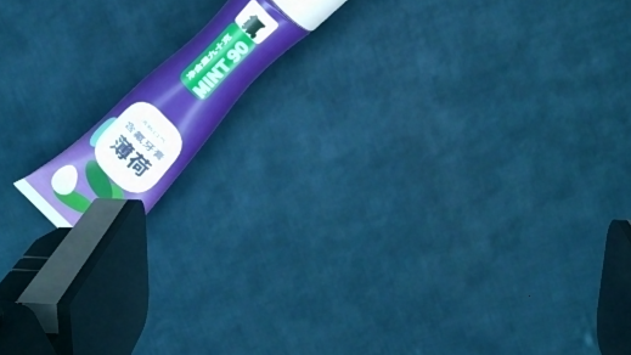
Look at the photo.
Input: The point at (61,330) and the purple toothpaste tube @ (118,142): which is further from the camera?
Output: the purple toothpaste tube @ (118,142)
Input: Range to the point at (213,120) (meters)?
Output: around 0.372 m
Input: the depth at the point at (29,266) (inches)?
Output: around 5.3 in
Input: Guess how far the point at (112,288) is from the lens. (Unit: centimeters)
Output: around 13.5 cm
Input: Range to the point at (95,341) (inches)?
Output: around 5.0 in
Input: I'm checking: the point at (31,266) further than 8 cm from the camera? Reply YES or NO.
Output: YES
